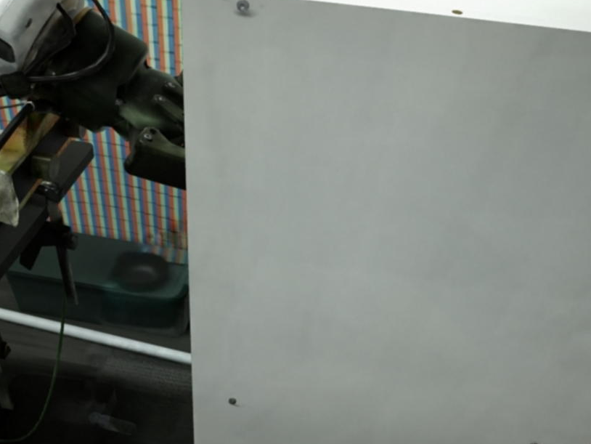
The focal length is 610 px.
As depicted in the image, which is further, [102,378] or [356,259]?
[102,378]

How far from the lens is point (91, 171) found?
1854mm

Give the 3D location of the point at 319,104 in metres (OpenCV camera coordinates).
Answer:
(0.012, -0.060, 0.306)

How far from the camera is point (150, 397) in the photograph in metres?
1.743

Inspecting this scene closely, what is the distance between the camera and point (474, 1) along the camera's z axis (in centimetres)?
29.6

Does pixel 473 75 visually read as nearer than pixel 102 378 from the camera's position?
Yes

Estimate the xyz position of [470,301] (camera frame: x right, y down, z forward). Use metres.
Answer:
(0.108, 0.049, 0.376)

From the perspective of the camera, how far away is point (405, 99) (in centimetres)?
30.0

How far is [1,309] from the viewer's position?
191.2 cm

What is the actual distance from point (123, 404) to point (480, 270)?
1561 millimetres

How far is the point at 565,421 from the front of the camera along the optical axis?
1.424ft

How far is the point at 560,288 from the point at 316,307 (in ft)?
0.484

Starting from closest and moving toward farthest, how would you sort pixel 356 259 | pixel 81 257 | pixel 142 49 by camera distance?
pixel 356 259, pixel 142 49, pixel 81 257

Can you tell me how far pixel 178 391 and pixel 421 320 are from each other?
4.930 ft

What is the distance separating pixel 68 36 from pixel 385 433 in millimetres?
359

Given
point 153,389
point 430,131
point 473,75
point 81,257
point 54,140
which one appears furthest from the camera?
point 81,257

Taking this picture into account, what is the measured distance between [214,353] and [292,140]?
0.184 metres

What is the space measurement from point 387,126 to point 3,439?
4.812 ft

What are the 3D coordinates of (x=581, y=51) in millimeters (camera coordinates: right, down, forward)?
(131, -78, 277)

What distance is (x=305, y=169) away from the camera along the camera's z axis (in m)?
0.331

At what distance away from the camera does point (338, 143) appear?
0.319 m

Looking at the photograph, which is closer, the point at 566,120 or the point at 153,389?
the point at 566,120

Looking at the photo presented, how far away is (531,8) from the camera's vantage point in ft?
0.966
